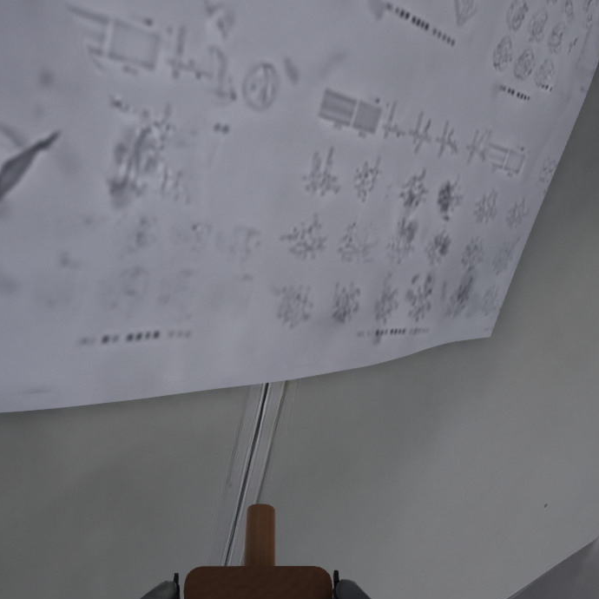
How far do you reckon pixel x=142, y=215 is from pixel x=314, y=580?
A) 3 cm
B) 2 cm
C) 6 cm
D) 11 cm
D)
What is the distance between the camera and pixel x=254, y=25?
A) 38 cm
B) 17 cm
C) 25 cm
D) 11 cm
B)
How far does pixel x=98, y=179 lie from the point of view of this shot?
A) 6 cm
B) 10 cm
C) 15 cm
C)
How far is pixel x=314, y=580 from where the picture was taken?
A) 5 cm
B) 1 cm
C) 3 cm
D) 11 cm
D)
